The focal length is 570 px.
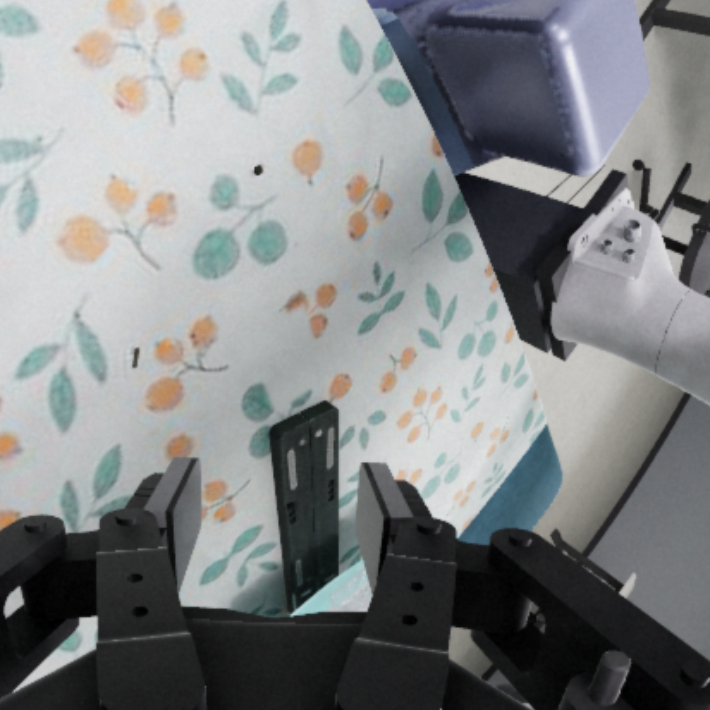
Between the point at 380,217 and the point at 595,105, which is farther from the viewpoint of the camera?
the point at 595,105

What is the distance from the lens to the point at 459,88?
597mm

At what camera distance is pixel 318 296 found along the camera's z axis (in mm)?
416

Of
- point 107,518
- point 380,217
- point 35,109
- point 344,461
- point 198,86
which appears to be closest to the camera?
point 107,518

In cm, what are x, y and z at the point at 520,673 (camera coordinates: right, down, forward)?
(3.3, 5.9, 9.4)

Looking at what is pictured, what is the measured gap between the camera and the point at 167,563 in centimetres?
8.1

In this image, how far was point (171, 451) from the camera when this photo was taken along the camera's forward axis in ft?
1.25

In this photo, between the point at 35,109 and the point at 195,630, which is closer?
the point at 195,630

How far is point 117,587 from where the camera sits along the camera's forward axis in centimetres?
7.3

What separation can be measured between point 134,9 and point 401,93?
0.20 m

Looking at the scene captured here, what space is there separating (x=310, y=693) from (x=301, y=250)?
346 millimetres

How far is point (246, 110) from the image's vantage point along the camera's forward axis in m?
0.32

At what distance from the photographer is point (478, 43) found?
0.51 meters

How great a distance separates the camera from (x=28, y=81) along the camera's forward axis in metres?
0.22

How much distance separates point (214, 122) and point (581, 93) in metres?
0.39

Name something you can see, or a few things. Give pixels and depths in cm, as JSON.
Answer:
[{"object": "black folded stand", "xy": [294, 465], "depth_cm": 45.5}]

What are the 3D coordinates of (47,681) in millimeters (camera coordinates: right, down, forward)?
(-39, 42, 57)

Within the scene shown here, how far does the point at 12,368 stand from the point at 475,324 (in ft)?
1.43
